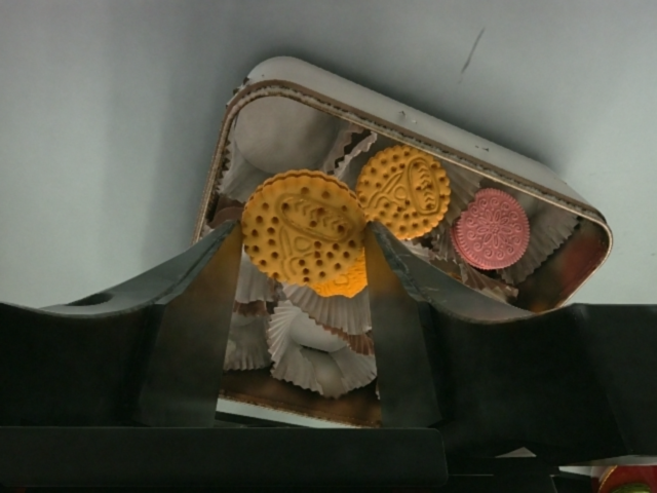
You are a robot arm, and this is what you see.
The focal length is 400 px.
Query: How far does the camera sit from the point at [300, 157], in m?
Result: 0.219 meters
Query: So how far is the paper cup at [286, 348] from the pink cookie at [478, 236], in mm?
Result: 155 millimeters
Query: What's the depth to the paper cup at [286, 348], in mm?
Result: 290 millimeters
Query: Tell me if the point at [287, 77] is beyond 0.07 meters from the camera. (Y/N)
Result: Y
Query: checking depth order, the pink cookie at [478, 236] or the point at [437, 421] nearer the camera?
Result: the point at [437, 421]
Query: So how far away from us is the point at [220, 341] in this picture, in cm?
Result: 12.3 centimeters
